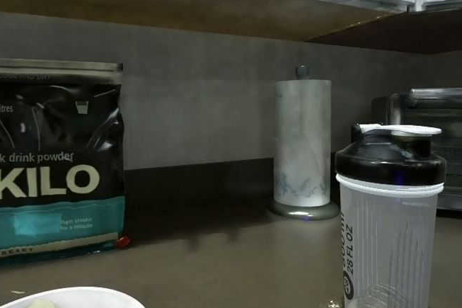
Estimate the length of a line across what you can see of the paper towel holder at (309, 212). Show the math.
Physical span ≈ 16.2 cm
Edge pixels: (266, 207), (339, 211)
Span in pixels = √((339 - 266)² + (211 - 207)²) = 73 px
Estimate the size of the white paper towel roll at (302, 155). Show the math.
Physical span ≈ 27.9 cm
Edge pixels: (302, 80), (302, 206)
Span in pixels = 206 - 80 = 126 px
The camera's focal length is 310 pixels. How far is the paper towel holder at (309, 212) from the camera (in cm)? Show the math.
Distance from the camera = focal length · physical span / span in pixels = 310 · 16.2 / 73 = 68.8 cm
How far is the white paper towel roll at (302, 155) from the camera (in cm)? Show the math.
Distance from the camera = focal length · physical span / span in pixels = 310 · 27.9 / 126 = 68.6 cm
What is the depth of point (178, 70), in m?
0.76
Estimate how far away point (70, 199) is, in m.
0.51
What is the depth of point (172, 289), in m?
0.42
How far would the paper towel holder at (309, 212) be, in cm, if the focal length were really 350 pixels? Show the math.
Distance from the camera = focal length · physical span / span in pixels = 350 · 16.2 / 73 = 77.7 cm
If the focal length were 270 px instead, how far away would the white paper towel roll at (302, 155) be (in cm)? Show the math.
Distance from the camera = focal length · physical span / span in pixels = 270 · 27.9 / 126 = 59.8 cm
